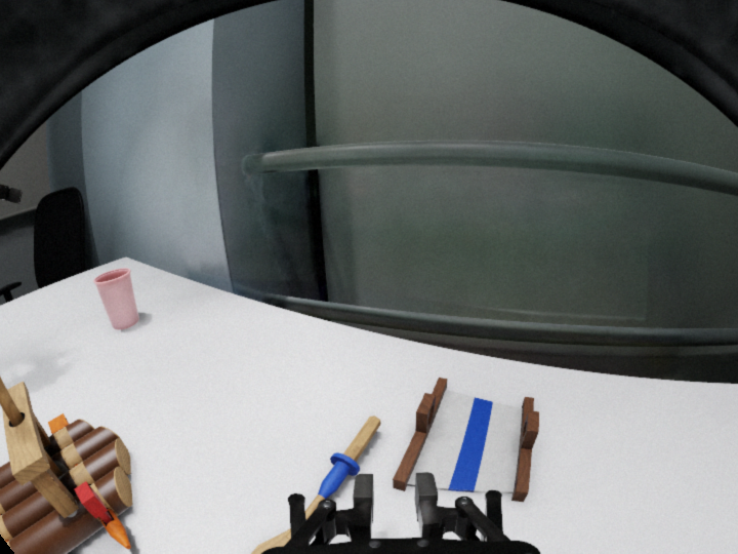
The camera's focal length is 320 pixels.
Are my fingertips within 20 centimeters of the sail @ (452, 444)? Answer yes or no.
Yes
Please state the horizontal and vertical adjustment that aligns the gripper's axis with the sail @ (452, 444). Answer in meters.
0.050 meters to the right, 0.034 meters down
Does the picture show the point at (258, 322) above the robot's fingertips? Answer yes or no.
Yes
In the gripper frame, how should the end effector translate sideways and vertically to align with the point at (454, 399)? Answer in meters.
0.061 meters to the right, 0.016 meters down
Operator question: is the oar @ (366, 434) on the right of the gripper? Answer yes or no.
No
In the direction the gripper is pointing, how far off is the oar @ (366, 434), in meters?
0.094 meters
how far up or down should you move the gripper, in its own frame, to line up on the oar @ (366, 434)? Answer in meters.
0.022 meters down
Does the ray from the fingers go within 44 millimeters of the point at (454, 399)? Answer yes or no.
No
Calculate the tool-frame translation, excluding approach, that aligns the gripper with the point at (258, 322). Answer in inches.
7.2 inches to the left, 1.1 inches up
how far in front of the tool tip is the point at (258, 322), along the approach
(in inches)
12.0 inches
